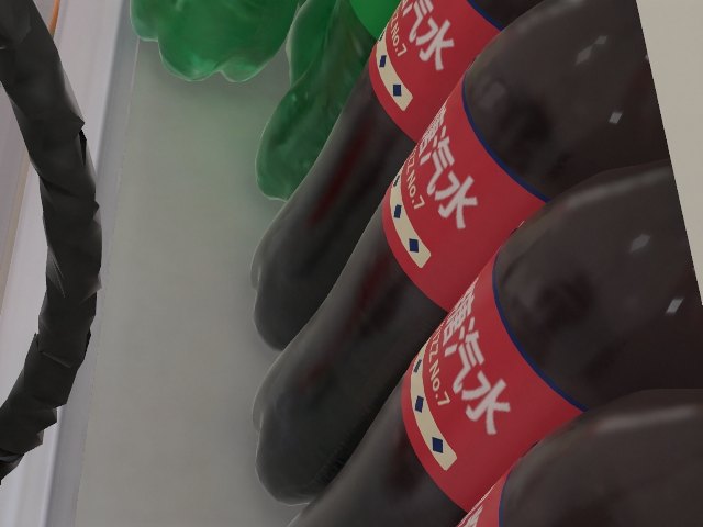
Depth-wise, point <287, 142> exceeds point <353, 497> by 6.0 in.
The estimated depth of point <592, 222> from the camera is 12.9 in.
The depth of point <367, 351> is 16.9 in.
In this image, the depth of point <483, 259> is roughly 15.4 in.
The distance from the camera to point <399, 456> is 14.8 in.
